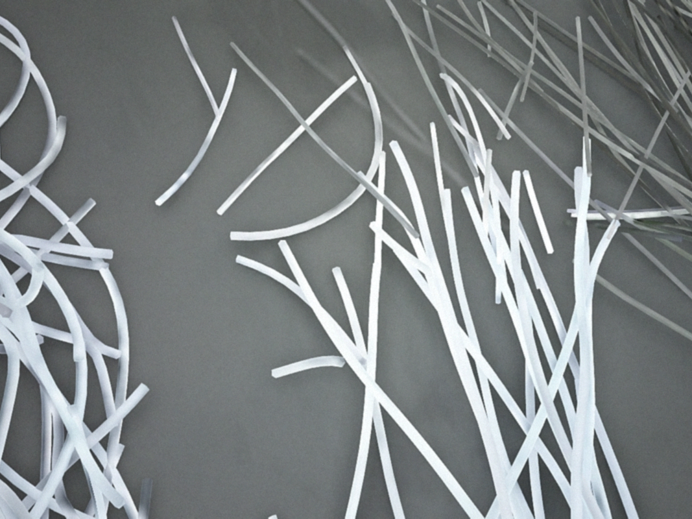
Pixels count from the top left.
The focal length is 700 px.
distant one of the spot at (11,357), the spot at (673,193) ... the spot at (673,193)
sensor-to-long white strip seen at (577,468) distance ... 10.9 in
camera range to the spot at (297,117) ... 14.7 in
